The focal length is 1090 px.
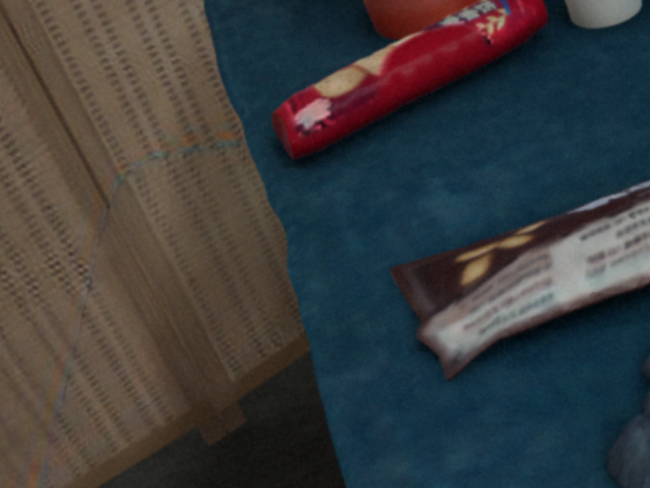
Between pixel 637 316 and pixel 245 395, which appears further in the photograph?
pixel 245 395

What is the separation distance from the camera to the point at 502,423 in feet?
1.683

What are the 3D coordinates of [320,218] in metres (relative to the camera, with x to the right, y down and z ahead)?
(-0.003, -0.016, 0.694)

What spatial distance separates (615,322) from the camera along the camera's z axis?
21.33 inches

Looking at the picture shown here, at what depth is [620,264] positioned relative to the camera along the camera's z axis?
54.2 cm

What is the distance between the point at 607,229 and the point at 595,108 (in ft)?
0.548

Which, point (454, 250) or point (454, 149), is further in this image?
point (454, 149)

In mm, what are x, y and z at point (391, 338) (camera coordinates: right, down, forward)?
(36, 51, 584)

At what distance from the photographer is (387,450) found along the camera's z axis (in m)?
0.522

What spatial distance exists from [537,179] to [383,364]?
16.6cm

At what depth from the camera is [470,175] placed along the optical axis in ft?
2.233

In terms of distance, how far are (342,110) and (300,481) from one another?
0.925 m

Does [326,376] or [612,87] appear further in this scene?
[612,87]

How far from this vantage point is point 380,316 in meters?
0.601

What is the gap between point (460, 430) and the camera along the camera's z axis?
0.518 meters

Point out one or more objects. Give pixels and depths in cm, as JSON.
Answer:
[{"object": "red snack packet", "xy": [414, 56], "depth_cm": 74.9}, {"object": "brown snack bag", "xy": [604, 229], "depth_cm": 55.2}]

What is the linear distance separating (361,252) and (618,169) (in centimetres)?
16.0

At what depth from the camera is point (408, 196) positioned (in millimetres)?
683
